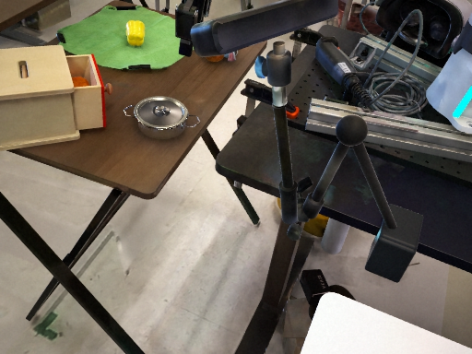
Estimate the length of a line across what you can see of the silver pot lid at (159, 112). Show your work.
True span ≈ 9.8 cm
Edges: (133, 112), (187, 112)
Span in pixels = 187 - 133 = 54 px
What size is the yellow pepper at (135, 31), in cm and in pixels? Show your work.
True span ≈ 5.6 cm
Edges: (135, 21), (135, 45)
Span in pixels = 45 - 21 = 24 px
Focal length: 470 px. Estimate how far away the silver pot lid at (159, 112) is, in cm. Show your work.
Distance from the camera = focal length * true span / span in pixels = 470 * 9.8 / 54 = 85.3 cm
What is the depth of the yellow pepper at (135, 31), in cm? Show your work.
Distance from the camera = focal length * true span / span in pixels = 470 * 5.6 / 24 = 109.7 cm
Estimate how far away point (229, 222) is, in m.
1.680
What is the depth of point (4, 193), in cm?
168.1
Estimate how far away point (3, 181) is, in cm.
172.4
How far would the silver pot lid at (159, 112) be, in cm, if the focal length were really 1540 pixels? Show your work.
Distance from the camera = focal length * true span / span in pixels = 1540 * 9.8 / 54 = 279.5 cm
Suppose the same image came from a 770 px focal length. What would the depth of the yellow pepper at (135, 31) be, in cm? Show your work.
Distance from the camera = focal length * true span / span in pixels = 770 * 5.6 / 24 = 179.7 cm
